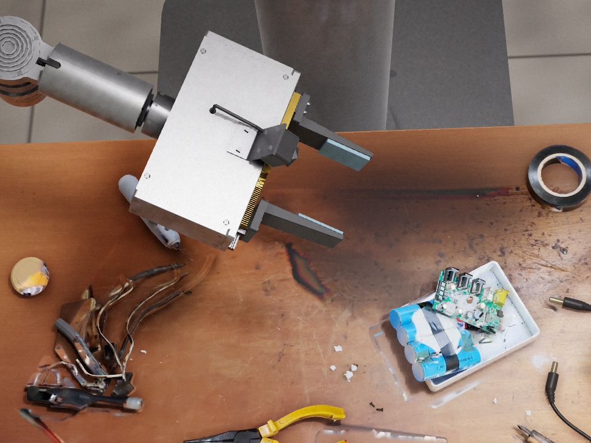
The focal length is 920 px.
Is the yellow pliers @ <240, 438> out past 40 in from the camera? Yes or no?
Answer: No
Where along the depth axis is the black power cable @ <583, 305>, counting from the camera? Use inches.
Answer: 35.4 in
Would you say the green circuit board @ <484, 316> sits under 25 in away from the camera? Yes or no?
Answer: No
